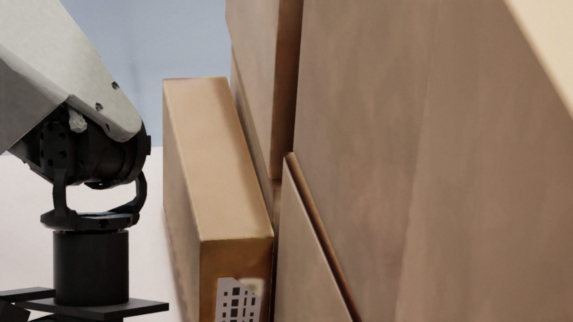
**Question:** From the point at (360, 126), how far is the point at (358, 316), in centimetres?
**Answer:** 13 cm

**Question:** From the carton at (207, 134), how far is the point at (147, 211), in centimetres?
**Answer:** 19 cm

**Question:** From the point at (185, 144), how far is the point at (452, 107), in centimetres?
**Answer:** 55 cm

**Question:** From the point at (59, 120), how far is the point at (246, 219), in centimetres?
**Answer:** 18 cm

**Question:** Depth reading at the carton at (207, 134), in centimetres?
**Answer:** 113 cm

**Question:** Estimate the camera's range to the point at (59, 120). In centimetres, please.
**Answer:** 95 cm

